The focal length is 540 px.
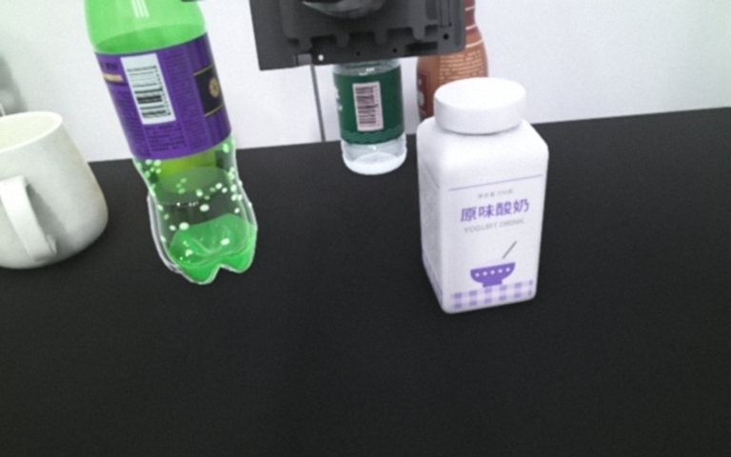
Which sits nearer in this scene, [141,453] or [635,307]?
[141,453]

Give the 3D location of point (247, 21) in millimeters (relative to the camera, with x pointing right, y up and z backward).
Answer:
(-107, 188, -490)

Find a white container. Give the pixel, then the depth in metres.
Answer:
[471,185], 0.271 metres

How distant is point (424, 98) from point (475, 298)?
0.194 metres

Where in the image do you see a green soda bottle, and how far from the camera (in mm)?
[170,135], 299 mm

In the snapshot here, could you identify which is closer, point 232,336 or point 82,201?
point 232,336

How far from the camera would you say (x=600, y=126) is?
1.690ft

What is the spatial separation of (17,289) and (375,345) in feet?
0.868

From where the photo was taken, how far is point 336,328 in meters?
0.315

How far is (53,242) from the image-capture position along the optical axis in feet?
1.251

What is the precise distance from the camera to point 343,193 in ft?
1.485

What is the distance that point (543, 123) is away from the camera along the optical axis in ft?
1.751

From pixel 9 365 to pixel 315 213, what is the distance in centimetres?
22.3

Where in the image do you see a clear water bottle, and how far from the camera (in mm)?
(363, 100), 435 mm

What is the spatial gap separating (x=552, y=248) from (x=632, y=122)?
232 mm

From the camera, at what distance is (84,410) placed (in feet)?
0.925

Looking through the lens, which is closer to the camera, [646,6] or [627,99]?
[646,6]

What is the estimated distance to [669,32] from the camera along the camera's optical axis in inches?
19.31

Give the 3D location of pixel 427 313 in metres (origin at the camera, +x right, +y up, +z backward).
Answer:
(0.037, -0.050, -0.318)

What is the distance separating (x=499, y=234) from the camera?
0.289 metres
